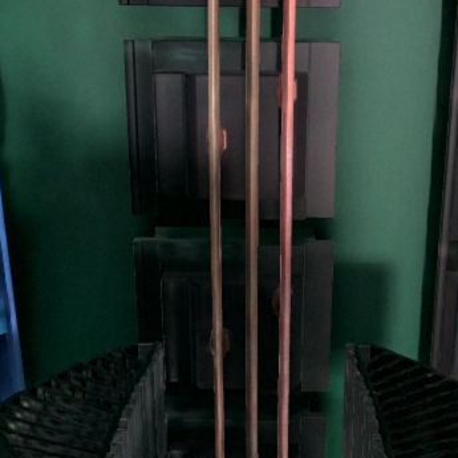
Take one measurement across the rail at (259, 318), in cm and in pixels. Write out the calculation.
True size ≈ 5.4 cm
Edge pixels: (136, 318), (330, 318)
Size in pixels = 330 - 136 = 194 px
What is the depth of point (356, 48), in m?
0.226
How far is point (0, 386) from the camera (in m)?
0.242
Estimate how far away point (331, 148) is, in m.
0.222
